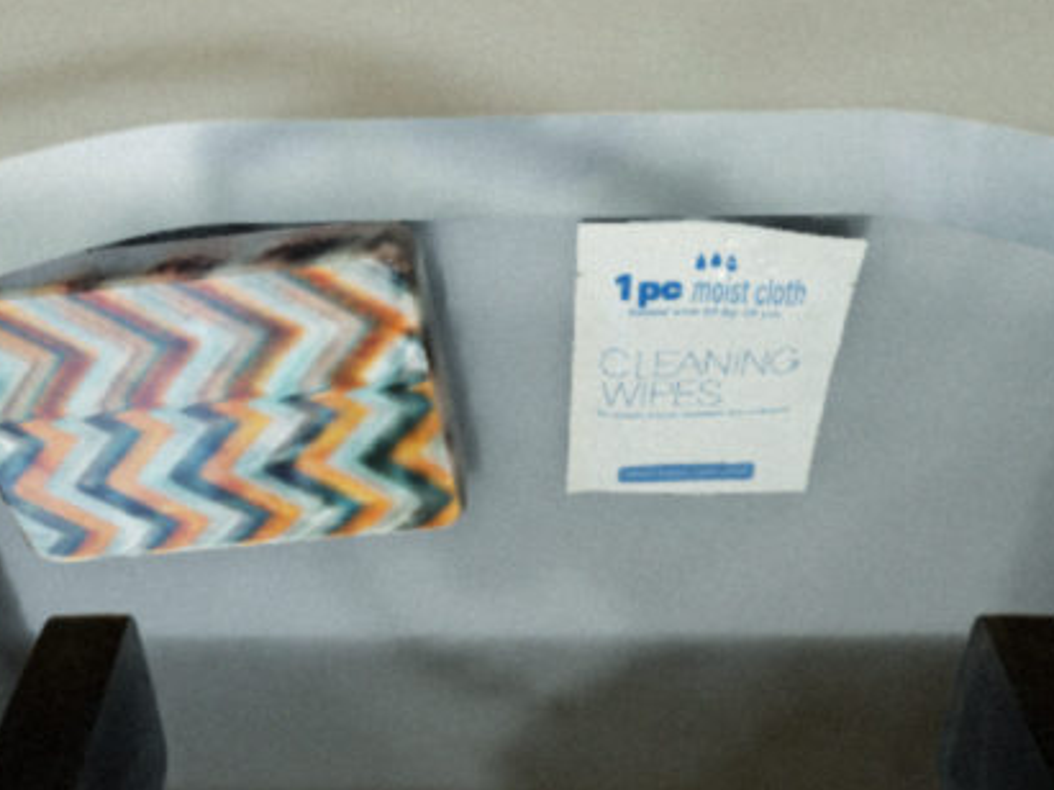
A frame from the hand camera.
the white sachet breadth - 5.8 cm
Distance (the zigzag patterned container near 270,365, the white sachet near 696,321) - 9.1 cm
the white sachet depth value - 25.5 cm
the zigzag patterned container observed depth - 24.5 cm
